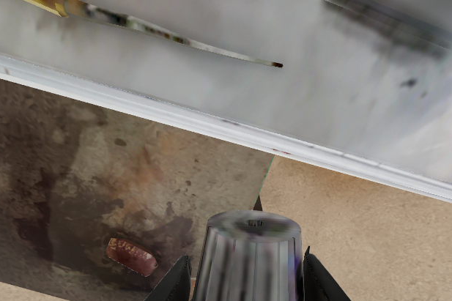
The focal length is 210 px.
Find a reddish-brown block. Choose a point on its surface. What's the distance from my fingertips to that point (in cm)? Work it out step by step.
Where the fingertips would meet: at (247, 263), depth ≈ 9.7 cm
Reddish-brown block: at (143, 264), depth ≈ 44.1 cm
Ahead = object depth - fingertip depth = 44.1 - 9.7 = 34.4 cm
Right of the fingertips ≈ -22.3 cm
Down from the fingertips ≈ 16.7 cm
Total distance = √(ahead² + right² + down²) = √(34.4² + (-22.3)² + 16.7²) = 44.3 cm
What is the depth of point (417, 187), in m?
0.177
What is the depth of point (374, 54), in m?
0.141
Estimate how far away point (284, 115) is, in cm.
14.6
